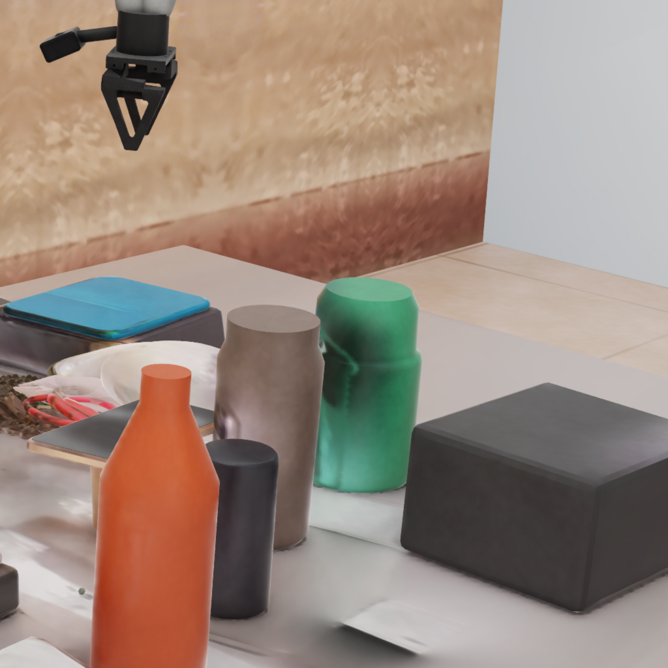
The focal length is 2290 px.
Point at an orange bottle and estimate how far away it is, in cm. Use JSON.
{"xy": [166, 547], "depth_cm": 155.0}
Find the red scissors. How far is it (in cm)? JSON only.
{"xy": [70, 404], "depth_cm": 214.0}
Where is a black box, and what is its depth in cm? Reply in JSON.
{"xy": [567, 490], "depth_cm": 177.1}
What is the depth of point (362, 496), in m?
2.011
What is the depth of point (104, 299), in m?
2.342
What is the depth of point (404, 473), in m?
2.035
